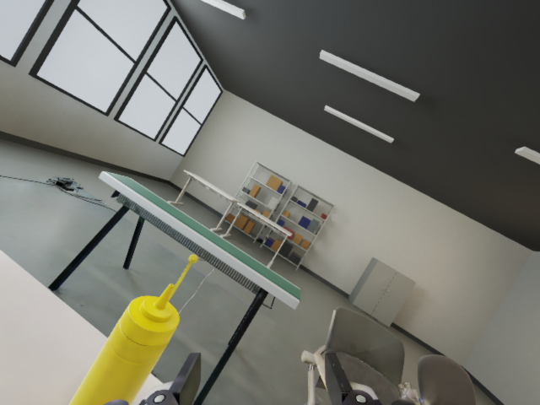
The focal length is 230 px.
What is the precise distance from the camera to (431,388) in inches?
40.66

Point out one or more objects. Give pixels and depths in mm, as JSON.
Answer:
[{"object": "yellow squeeze bottle", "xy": [105, 381], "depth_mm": 240}]

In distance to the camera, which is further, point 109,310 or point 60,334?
point 109,310

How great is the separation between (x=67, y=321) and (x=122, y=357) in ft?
0.784

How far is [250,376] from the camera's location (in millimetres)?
1550

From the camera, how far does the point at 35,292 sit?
402 millimetres

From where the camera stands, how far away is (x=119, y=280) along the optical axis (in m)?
1.717

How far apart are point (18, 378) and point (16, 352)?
0.134 ft

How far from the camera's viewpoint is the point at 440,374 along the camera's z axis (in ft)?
3.385

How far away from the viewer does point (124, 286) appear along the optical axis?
1688 millimetres

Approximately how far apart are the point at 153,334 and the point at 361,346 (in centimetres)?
110.5

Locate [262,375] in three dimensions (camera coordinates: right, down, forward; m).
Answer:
(-0.051, 1.231, 1.631)

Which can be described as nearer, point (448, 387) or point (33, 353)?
point (33, 353)

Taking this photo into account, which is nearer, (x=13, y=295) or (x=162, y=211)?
(x=13, y=295)

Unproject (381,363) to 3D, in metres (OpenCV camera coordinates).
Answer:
(0.521, 0.750, 1.066)

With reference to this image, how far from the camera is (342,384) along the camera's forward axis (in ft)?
0.413

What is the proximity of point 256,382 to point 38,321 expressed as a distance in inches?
62.31

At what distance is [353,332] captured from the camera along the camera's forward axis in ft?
3.441
